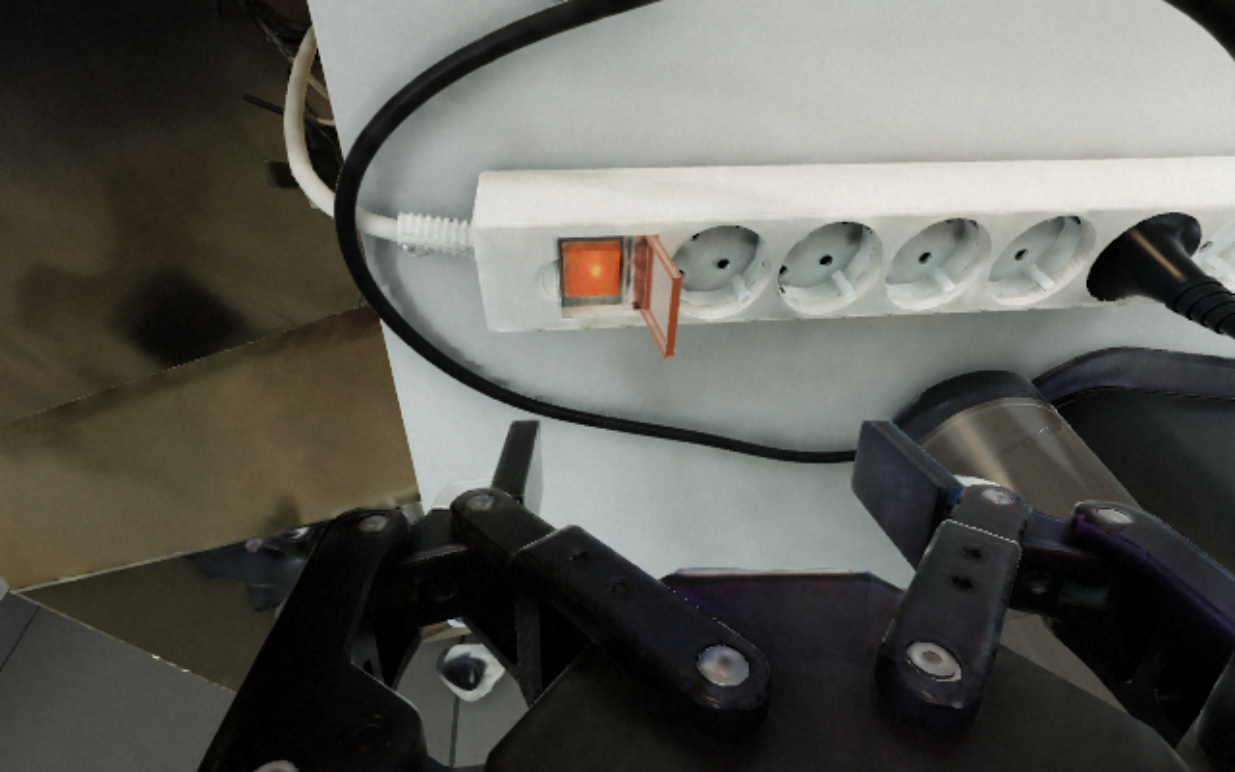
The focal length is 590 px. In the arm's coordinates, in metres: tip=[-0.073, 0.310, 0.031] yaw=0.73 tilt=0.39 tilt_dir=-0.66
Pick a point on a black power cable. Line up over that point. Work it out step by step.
Black power cable: at (439, 80)
Going straight down, the gripper lands at: (669, 345)
Gap right in the picture ≈ -0.070 m
Gap up in the picture ≈ 0.070 m
Picture right, in the arm's axes = (cos(yaw), sin(yaw)) = (cos(0.73), sin(0.73)) = (0.745, 0.667)
Picture up, in the arm's axes = (-sin(yaw), cos(yaw)) = (-0.667, 0.745)
Move = gap right × picture right + gap up × picture up = -0.070 × (0.745, 0.667) + 0.070 × (-0.667, 0.745) = (-0.099, 0.005) m
Goal = tip + move = (-0.073, 0.310) + (-0.099, 0.005) = (-0.172, 0.315) m
Distance to move = √((-0.099)² + 0.005²) = 0.099 m
Lined up before moving (within 0.02 m)? 0.099 ≥ 0.02, so no
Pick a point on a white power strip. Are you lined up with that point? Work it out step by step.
White power strip: at (550, 224)
Going straight down, the gripper lands at: (669, 345)
Gap right in the picture ≈ -0.038 m
Gap up in the picture ≈ 0.033 m
Picture right, in the arm's axes = (cos(yaw), sin(yaw)) = (cos(0.73), sin(0.73)) = (0.745, 0.667)
Picture up, in the arm's axes = (-sin(yaw), cos(yaw)) = (-0.667, 0.745)
Move = gap right × picture right + gap up × picture up = -0.038 × (0.745, 0.667) + 0.033 × (-0.667, 0.745) = (-0.050, -0.001) m
Goal = tip + move = (-0.073, 0.310) + (-0.050, -0.001) = (-0.123, 0.309) m
Distance to move = √((-0.050)² + (-0.001)²) = 0.050 m
Lined up (within 0.02 m)? 0.050 ≥ 0.02, so no
